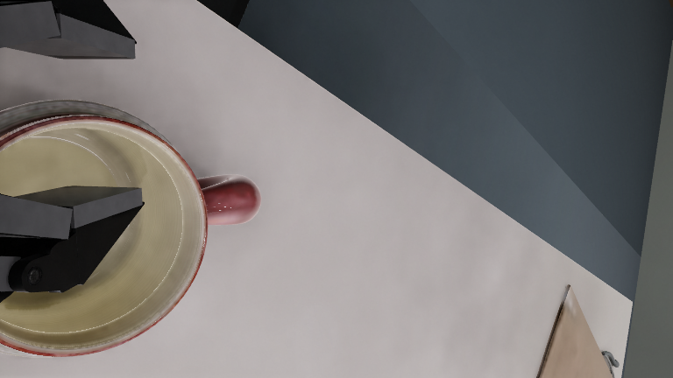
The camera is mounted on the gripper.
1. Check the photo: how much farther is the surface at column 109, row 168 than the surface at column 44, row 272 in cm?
11.7 cm
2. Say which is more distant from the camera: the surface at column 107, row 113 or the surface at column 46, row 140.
the surface at column 46, row 140
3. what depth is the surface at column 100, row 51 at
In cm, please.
13.5 cm
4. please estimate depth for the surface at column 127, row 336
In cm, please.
15.5 cm
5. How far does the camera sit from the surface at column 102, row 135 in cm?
21.8 cm
